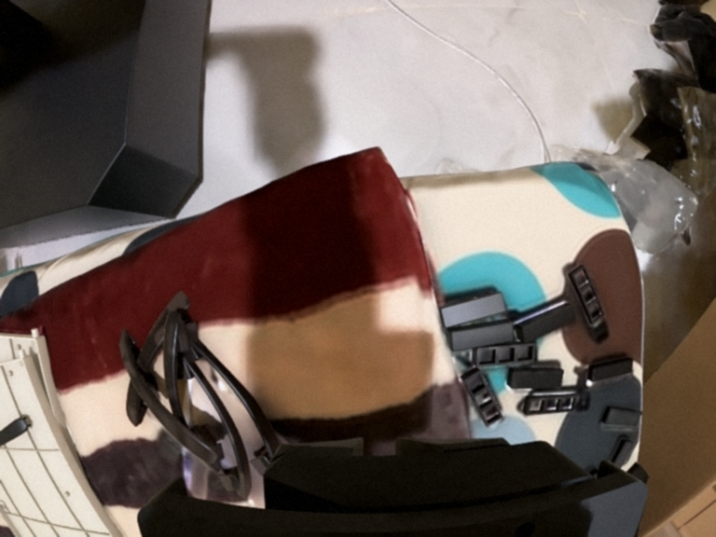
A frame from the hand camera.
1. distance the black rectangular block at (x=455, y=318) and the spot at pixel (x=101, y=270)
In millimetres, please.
262mm
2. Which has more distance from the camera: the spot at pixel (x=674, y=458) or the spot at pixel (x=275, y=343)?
the spot at pixel (x=674, y=458)
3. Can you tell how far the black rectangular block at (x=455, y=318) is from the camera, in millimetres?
219mm
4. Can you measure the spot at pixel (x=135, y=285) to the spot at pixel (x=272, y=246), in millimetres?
114mm
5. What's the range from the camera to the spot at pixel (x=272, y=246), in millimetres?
198mm
